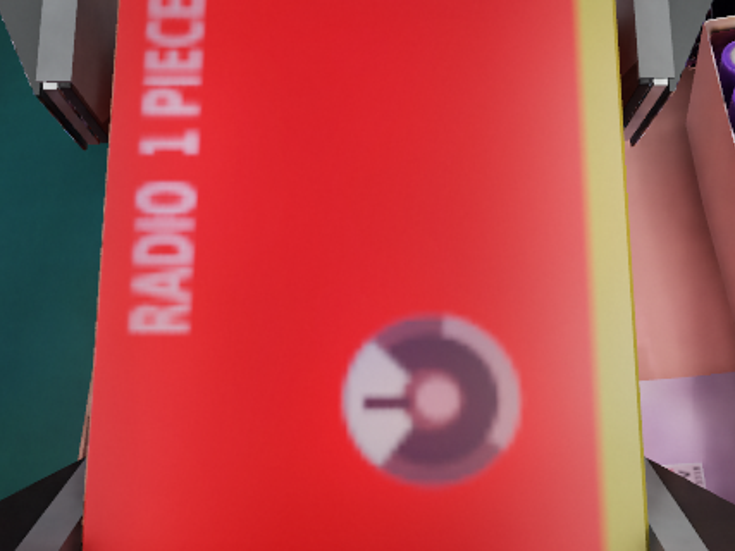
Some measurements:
Operator: what depth is pixel (660, 477) at
(in cm)
Robot: 15.4 cm.
Operator: What is the distance between pixel (462, 526) and pixel (331, 176), measured point to point (cm)?
Robot: I'd say 5.7 cm.
Operator: Tell me the distance from the camera to pixel (186, 266). (in cm)
Robot: About 14.7 cm from the camera.
Operator: I'd like the distance from the camera to pixel (596, 281). (in cm)
Robot: It's 14.6 cm away.
Operator: Find the distance between pixel (331, 176) and the camera. (in cm)
Robot: Somewhere near 15.0 cm.
Operator: What depth does the camera see pixel (97, 130) at (cm)?
Robot: Pixel (97, 130) sits about 18.0 cm away.
Operator: What distance is pixel (462, 526) from the camera at (cm)?
Robot: 13.8 cm from the camera.
